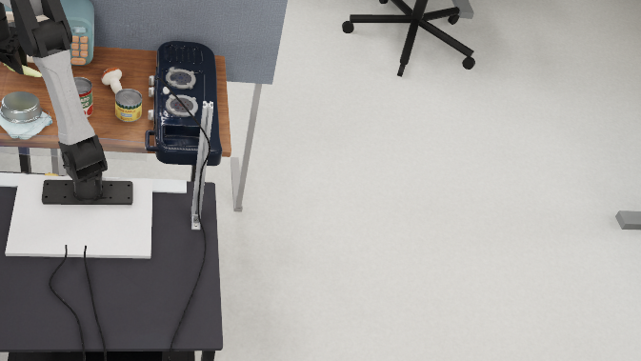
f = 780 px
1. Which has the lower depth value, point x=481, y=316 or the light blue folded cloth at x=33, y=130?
It looks like the light blue folded cloth at x=33, y=130 is nearer.
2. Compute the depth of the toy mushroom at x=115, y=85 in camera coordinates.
Its depth is about 6.7 ft.
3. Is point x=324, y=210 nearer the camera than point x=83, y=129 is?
no
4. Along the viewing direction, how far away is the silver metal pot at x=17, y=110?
Estimated at 6.2 ft.
